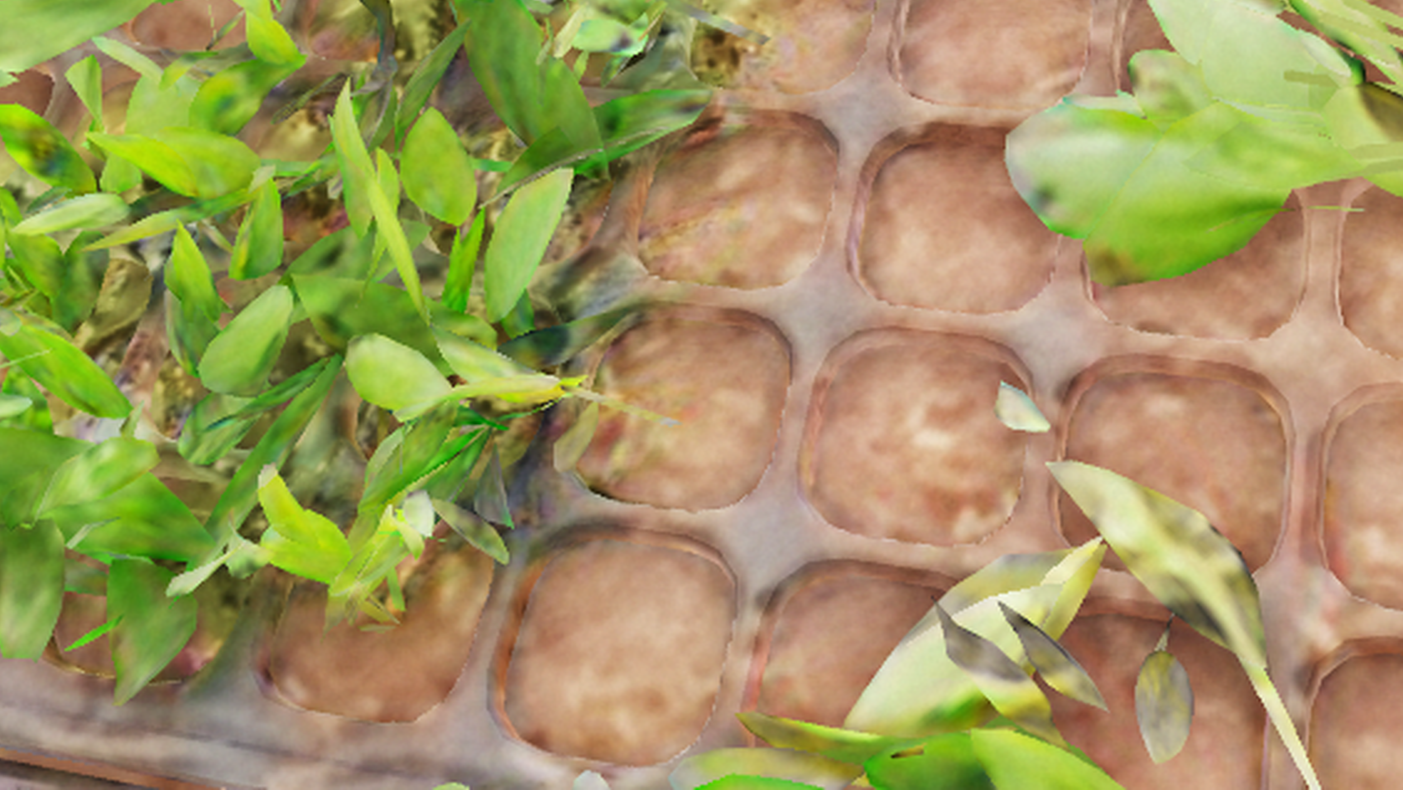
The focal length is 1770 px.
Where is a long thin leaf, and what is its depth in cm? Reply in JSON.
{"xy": [1133, 515], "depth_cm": 28.0}
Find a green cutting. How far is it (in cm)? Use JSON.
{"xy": [1083, 147], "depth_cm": 30.7}
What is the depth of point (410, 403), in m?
0.276
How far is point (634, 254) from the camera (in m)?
0.328
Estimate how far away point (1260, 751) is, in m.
0.267
